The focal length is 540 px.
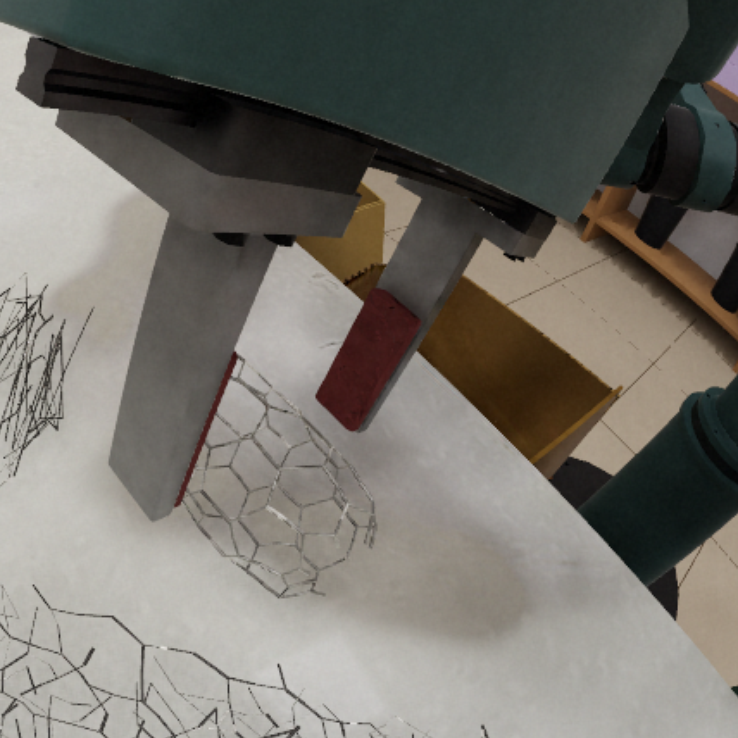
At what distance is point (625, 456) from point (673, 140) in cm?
141.7

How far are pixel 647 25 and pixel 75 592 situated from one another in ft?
0.651

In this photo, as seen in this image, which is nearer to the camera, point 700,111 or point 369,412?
point 369,412

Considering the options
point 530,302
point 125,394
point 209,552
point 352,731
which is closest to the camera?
point 125,394

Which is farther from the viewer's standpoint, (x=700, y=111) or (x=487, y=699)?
(x=700, y=111)

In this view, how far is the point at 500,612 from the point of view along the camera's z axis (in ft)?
0.491

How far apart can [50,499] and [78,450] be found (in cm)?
1.9

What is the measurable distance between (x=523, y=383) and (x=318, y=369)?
1.128 ft

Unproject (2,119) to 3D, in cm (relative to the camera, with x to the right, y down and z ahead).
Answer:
(-26.7, -19.6, 31.1)

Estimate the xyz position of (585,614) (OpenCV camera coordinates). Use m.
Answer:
(0.073, 0.078, 0.155)

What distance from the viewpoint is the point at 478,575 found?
15.7cm

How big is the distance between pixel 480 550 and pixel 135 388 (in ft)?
0.391

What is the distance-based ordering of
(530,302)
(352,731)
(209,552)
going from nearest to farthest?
(352,731) < (209,552) < (530,302)

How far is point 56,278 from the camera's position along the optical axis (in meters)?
0.203

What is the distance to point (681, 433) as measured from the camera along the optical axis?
565 mm

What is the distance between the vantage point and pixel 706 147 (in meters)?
0.252

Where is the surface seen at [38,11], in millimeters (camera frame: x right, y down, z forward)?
(-26, -31, 32)

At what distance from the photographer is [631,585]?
0.167 metres

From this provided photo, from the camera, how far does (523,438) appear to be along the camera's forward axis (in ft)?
1.706

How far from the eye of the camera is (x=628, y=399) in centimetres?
167.8

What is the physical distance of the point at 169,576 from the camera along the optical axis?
0.133m

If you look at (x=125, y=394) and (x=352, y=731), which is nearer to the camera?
(x=125, y=394)
